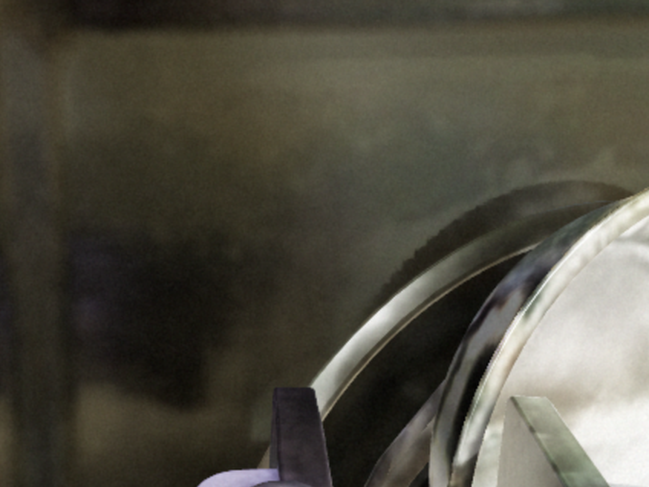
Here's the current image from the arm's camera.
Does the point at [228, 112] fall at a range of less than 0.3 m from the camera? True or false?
true
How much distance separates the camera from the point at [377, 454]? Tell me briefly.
About 0.207 m.
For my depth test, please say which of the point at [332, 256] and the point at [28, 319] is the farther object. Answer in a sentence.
The point at [332, 256] is the farther one.
